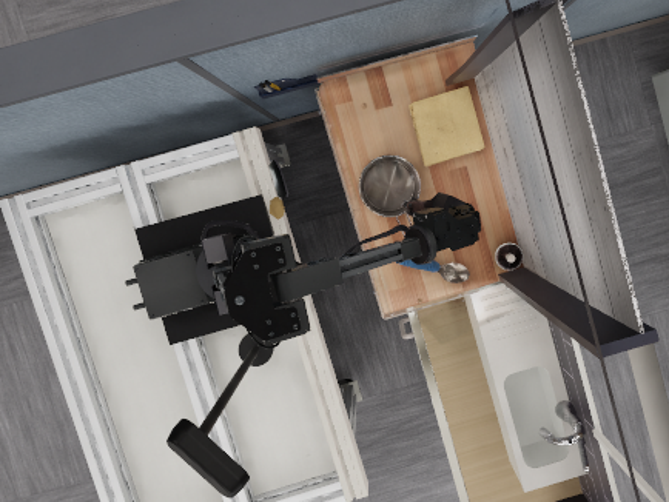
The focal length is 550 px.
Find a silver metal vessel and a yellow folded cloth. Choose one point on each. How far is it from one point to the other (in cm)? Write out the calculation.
Silver metal vessel: pixel (393, 174), depth ≈ 90.8 cm
Yellow folded cloth: pixel (450, 122), depth ≈ 90.0 cm
Difference in the image plane ≈ 12.8 cm
Depth difference = 90.8 - 90.0 = 0.8 cm
Distance = √(difference in the image plane² + depth difference²) = √(12.8² + 0.8²) = 12.8 cm
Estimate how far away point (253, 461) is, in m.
0.970
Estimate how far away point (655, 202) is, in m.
1.476
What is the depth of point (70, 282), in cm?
94.0
